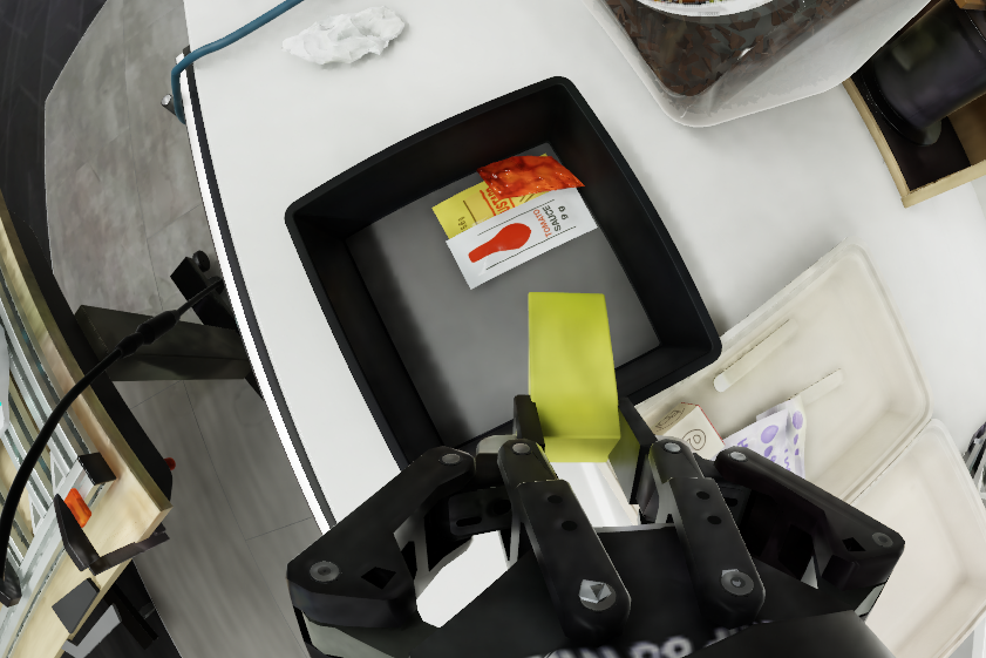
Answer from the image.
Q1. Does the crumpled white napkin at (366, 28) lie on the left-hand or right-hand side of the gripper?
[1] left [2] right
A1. 1

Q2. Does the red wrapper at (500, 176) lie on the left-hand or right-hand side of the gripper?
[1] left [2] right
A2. 1

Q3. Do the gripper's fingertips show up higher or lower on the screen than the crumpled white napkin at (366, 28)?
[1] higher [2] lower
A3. 2

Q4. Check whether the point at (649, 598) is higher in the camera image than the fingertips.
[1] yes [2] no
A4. 2

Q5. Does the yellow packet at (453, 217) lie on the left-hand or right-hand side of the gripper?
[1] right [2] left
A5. 2

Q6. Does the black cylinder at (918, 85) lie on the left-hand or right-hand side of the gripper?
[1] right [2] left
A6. 1

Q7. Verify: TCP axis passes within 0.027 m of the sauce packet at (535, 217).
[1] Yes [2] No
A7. 2

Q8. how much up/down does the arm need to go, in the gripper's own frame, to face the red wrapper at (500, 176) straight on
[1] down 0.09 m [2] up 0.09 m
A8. 2

